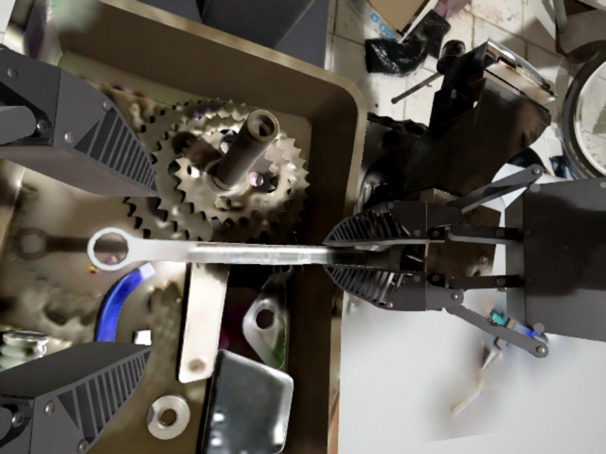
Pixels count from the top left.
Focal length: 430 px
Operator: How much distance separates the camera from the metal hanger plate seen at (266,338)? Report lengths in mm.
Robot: Around 422mm.
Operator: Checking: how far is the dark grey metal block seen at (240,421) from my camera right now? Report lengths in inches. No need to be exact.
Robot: The depth is 15in.
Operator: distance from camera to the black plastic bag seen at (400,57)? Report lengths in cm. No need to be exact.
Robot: 148cm, roughly.
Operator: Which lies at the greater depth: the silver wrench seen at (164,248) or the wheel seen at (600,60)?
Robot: The wheel is deeper.
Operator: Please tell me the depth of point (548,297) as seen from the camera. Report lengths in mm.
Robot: It's about 212mm away.
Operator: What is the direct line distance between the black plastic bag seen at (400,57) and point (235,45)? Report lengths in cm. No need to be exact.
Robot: About 126cm, straight-line.
